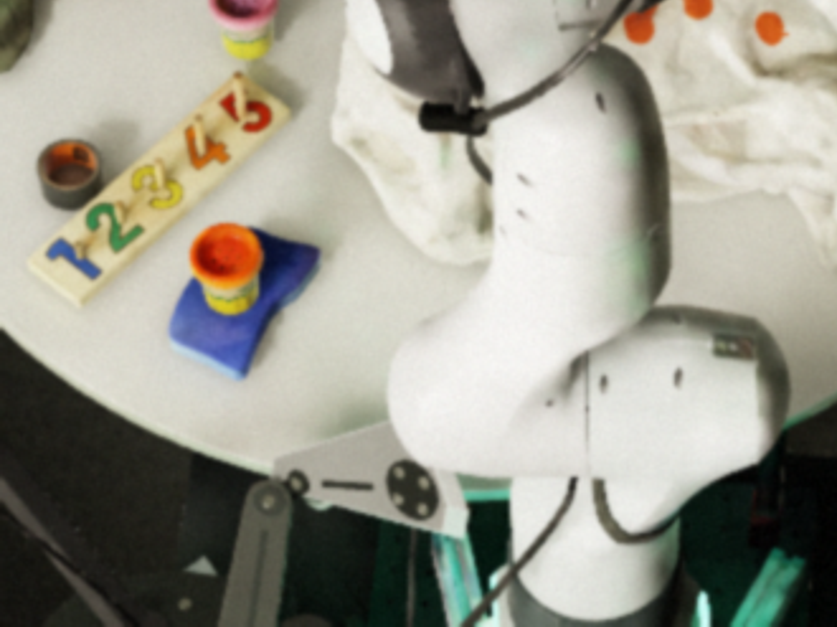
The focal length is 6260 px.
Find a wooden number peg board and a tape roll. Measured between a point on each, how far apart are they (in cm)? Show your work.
Wooden number peg board: pixel (181, 186), depth ≈ 447.5 cm
Tape roll: pixel (92, 189), depth ≈ 446.8 cm
Difference in the image plane ≈ 6.3 cm
Depth difference = 447.5 − 446.8 = 0.7 cm
Total distance = √(difference in the image plane² + depth difference²) = √(6.3² + 0.7²) = 6.3 cm
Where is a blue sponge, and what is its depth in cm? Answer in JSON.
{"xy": [292, 260], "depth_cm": 443.7}
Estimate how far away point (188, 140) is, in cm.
449.8
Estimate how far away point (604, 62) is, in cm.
380.7
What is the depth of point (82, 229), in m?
4.454
